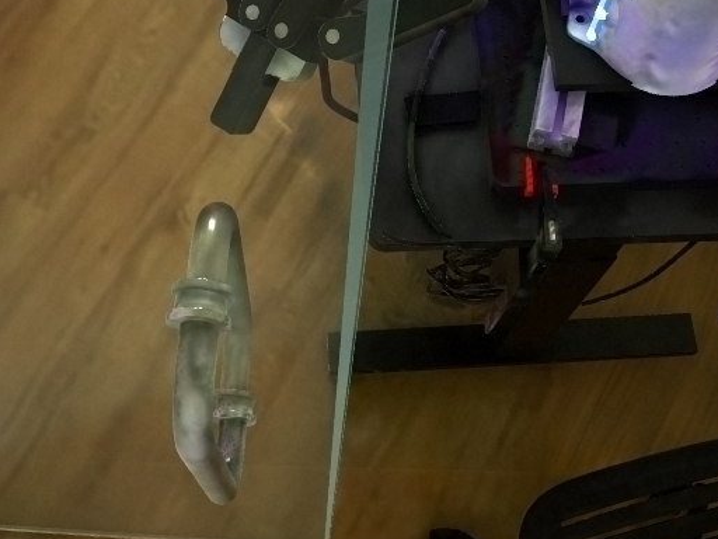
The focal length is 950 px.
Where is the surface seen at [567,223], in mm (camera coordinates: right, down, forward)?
(198, -43, 916)

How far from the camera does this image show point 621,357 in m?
1.592

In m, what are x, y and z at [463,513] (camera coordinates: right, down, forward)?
(0.170, 0.397, 1.545)

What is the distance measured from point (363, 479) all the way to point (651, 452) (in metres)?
0.484

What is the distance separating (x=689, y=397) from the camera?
1.634 meters

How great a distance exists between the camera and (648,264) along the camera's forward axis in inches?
67.86

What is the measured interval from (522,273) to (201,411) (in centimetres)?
55.0

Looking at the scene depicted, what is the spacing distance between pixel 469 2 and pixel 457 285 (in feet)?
2.771

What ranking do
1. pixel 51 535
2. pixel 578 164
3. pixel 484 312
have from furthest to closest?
pixel 484 312 → pixel 51 535 → pixel 578 164

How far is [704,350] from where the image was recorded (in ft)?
5.471

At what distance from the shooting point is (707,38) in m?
0.841

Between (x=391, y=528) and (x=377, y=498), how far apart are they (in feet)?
0.171

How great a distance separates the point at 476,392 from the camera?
1.621m

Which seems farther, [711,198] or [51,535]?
[51,535]

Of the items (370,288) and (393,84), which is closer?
(393,84)

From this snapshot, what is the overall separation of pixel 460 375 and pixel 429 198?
0.763 metres

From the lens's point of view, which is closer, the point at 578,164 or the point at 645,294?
the point at 578,164

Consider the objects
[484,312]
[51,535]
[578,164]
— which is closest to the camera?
[578,164]

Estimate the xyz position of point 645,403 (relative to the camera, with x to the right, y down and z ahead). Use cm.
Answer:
(48.8, 22.8, 162.7)

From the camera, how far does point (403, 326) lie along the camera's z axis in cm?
166.0

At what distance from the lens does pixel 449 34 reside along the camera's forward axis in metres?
0.988

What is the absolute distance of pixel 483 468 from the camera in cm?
157.3

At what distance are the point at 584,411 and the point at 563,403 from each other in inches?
1.48
